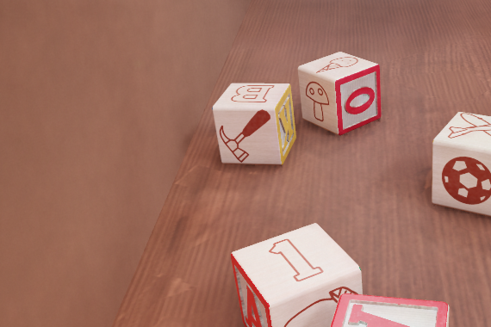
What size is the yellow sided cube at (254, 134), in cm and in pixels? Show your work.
Physical size ~ 3.9 cm
Edges: (254, 83), (254, 164)
Apparent size = 164 - 83 = 81 px
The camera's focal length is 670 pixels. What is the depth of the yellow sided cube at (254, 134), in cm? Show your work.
Distance from the camera = focal length * physical size / apparent size = 670 * 3.9 / 81 = 32.3 cm
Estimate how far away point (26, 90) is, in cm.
17.4
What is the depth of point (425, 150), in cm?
31.5
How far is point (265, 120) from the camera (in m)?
0.299
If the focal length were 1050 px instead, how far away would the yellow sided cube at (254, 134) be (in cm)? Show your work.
Distance from the camera = focal length * physical size / apparent size = 1050 * 3.9 / 81 = 50.6 cm
